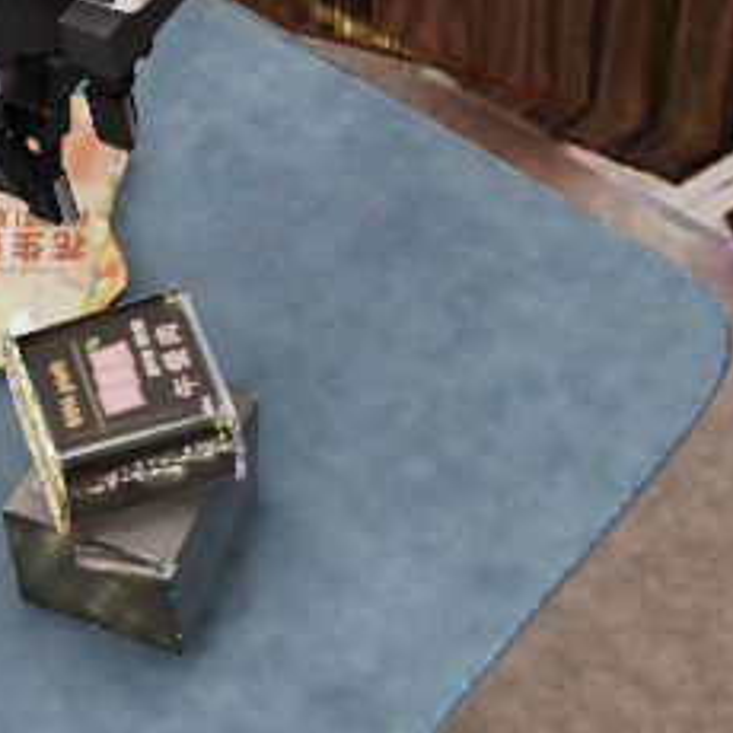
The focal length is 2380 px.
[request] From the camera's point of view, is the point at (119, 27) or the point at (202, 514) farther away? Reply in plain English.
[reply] The point at (202, 514), I'd say.
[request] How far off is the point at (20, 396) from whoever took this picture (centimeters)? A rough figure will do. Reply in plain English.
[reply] It's roughly 113 cm from the lens.
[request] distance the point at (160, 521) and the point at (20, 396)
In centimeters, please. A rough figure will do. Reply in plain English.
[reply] Straight line: 9 cm.
